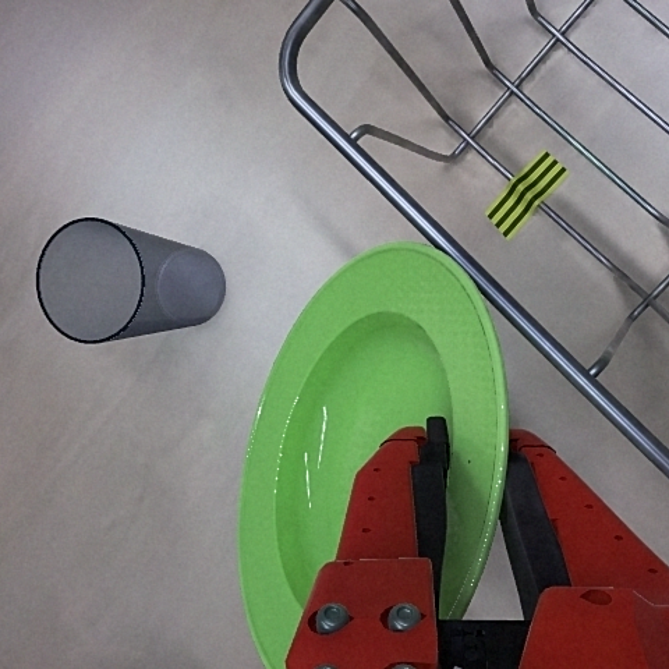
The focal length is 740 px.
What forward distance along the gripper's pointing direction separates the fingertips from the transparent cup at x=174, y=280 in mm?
108
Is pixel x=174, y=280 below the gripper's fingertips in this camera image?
no
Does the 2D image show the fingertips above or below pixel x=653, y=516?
above
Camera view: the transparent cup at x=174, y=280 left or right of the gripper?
left
